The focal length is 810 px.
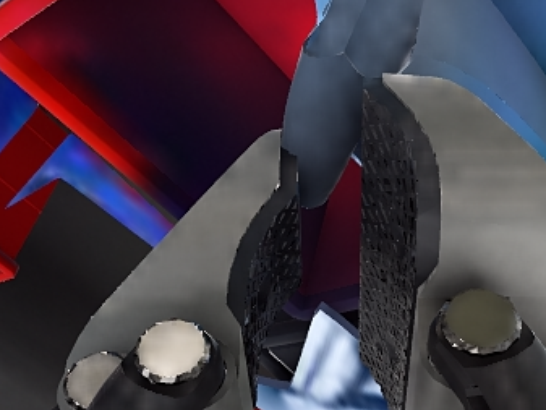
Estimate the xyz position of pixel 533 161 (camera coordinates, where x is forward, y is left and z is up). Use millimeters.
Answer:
(86, -28, 5)

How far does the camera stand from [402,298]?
0.345ft

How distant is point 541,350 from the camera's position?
76 mm

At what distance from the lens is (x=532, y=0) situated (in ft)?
0.53

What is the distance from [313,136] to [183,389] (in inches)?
1.77

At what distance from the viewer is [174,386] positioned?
8.3cm

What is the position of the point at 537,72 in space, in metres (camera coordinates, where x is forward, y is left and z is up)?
(0.163, -0.054, 0.027)

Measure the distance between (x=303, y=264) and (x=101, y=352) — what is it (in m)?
0.77

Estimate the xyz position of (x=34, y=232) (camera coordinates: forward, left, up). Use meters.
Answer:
(1.908, 0.548, -0.065)

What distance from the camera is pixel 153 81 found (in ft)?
2.53

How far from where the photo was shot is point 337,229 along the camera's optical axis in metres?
0.88

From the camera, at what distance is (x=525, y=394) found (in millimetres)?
71

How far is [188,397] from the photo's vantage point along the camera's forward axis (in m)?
0.08

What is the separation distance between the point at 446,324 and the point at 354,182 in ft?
2.75

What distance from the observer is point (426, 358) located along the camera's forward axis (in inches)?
3.24
